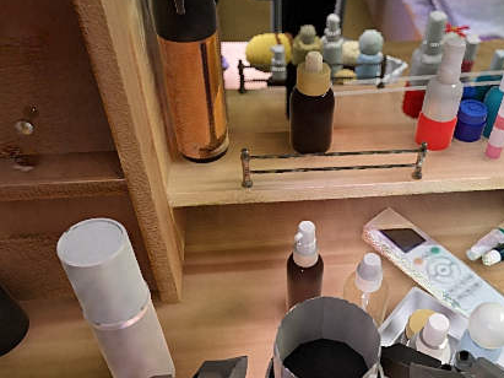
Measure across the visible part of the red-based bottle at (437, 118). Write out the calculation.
Actual size ~ 8.3 cm
Edges: (429, 150), (449, 72)
Apparent size = sqrt((449 - 429)**2 + (150 - 72)**2) = 81 px
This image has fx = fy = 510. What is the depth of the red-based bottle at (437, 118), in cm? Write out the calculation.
Distance = focal length * actual size / apparent size = 510 * 8.3 / 81 = 52.3 cm
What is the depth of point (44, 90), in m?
0.361
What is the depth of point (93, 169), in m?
0.391
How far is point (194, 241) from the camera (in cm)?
55.5
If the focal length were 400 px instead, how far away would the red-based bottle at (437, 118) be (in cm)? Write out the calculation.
Distance = focal length * actual size / apparent size = 400 * 8.3 / 81 = 41.0 cm
